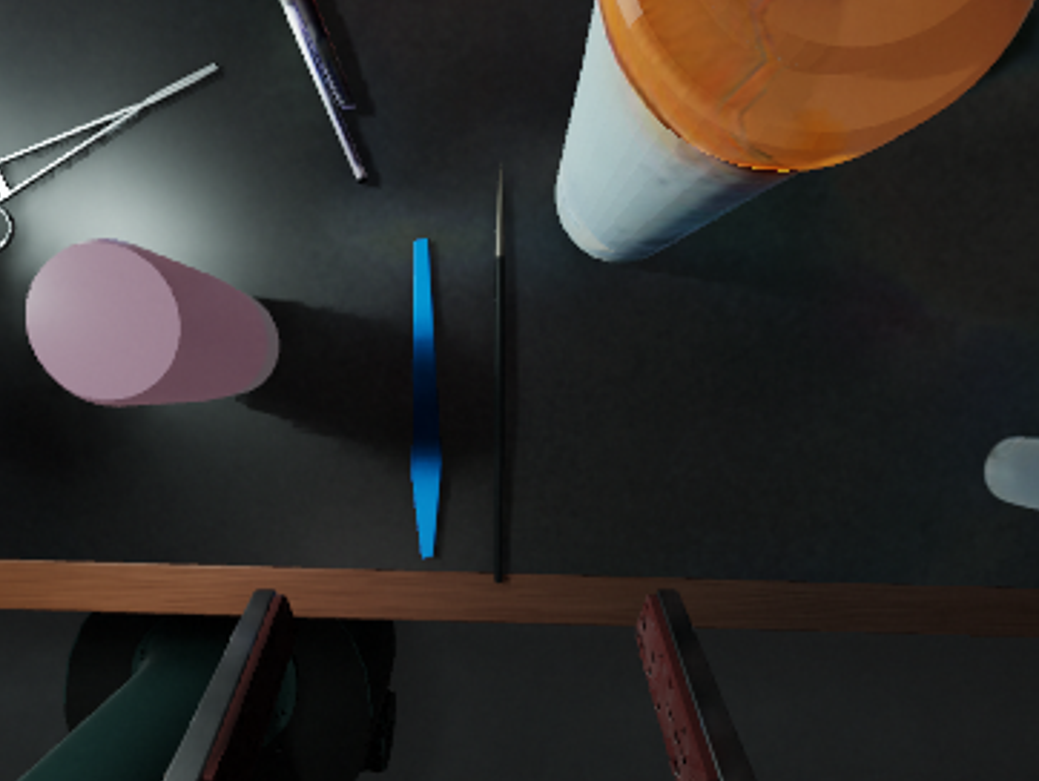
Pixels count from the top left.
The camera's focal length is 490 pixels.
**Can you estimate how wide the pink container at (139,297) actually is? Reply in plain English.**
About 4.7 centimetres across.

